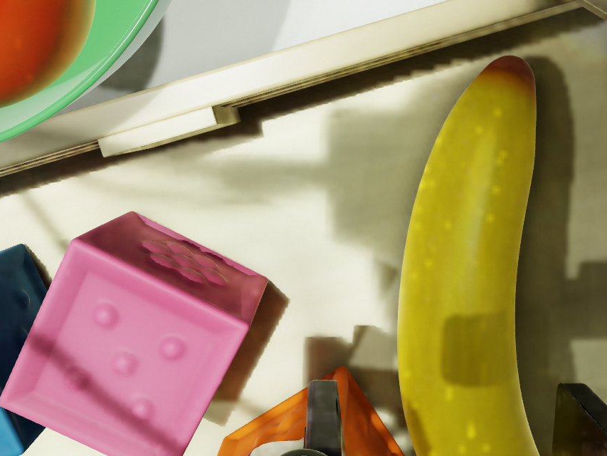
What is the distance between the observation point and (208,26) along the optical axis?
0.722ft

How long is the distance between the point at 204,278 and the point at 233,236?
0.029 meters

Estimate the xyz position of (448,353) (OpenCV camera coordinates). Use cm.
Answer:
(4.5, 3.9, 19.8)

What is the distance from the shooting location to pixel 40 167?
0.738ft

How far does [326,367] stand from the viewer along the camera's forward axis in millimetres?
234

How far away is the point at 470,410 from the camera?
0.650 ft

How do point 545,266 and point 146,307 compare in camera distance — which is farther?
point 545,266

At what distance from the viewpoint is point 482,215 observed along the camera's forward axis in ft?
0.627

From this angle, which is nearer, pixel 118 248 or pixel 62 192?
pixel 118 248

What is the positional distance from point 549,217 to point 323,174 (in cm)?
8.0

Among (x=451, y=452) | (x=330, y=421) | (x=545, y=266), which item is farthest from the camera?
(x=545, y=266)

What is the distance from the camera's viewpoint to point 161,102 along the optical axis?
172mm

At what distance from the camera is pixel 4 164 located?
176 mm

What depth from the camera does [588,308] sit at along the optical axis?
0.743 feet

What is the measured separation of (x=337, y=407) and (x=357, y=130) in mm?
105

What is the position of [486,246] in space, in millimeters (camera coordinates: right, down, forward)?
(55, 5, 191)

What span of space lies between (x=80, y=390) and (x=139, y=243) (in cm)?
4.7
